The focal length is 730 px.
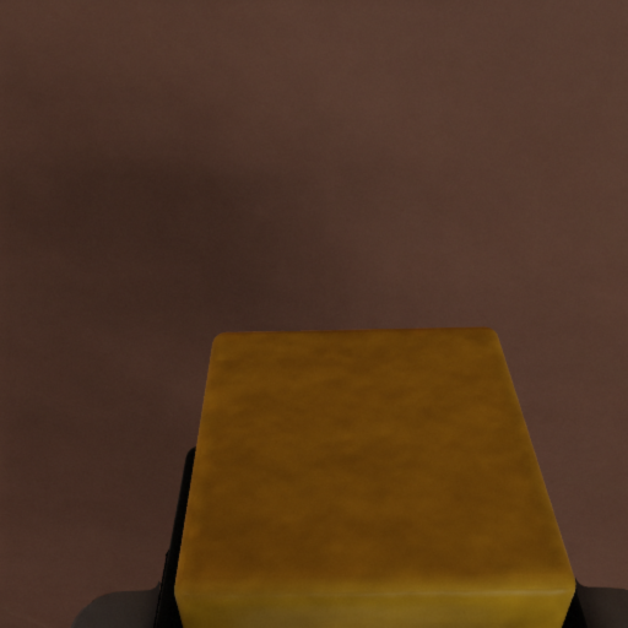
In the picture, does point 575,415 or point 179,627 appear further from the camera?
point 575,415

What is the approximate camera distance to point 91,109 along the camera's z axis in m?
0.211

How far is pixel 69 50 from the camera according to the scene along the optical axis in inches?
7.91

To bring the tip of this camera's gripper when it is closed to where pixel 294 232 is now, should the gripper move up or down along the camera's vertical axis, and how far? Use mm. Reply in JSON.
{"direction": "up", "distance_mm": 56}

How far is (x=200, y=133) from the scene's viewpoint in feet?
0.709

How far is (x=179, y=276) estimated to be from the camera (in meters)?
0.249

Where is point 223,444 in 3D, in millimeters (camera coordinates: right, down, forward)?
(-13, 19, 108)

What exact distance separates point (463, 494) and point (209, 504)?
0.035 m

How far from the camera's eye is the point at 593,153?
0.723ft

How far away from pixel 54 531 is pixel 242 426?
0.267m

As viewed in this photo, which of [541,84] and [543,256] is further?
[543,256]

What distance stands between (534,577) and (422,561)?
0.54 inches

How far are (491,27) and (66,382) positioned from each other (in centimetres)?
19.4

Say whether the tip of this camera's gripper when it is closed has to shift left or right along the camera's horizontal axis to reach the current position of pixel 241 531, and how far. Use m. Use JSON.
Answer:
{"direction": "left", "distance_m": 0.018}

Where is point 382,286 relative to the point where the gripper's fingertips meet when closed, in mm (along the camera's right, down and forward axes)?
(15, -39, 112)

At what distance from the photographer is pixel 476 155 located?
22.1cm

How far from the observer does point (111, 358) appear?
272mm

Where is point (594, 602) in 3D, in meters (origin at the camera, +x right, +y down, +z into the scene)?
(0.041, 0.043, 0.108)

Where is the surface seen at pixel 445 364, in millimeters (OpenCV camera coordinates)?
(22, 8, 121)

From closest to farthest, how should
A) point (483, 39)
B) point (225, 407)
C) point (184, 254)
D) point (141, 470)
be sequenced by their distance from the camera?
point (225, 407) < point (483, 39) < point (184, 254) < point (141, 470)

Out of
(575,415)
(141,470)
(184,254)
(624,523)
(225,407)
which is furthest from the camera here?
(624,523)

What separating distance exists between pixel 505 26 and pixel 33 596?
13.59 inches

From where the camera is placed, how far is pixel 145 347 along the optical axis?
26.9cm

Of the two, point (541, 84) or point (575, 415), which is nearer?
point (541, 84)

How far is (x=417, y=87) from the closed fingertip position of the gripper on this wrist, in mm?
118

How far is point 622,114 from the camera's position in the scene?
21.3 centimetres
